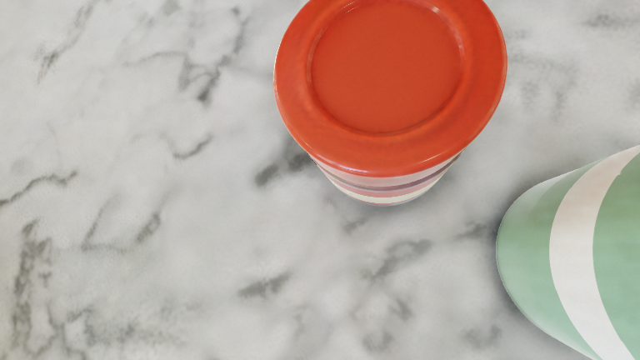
camera-to-point (78, 233) distance (millimeters): 129
point (30, 315) camera range (millimeters): 126
point (427, 354) to point (47, 111) dist (millimeters): 186
point (47, 111) depth from viewpoint (millimeters): 144
depth of point (378, 56) (millimeters): 61
point (487, 356) depth (millimeters): 94
3D distance between point (378, 56) and point (30, 315) (millimeters): 162
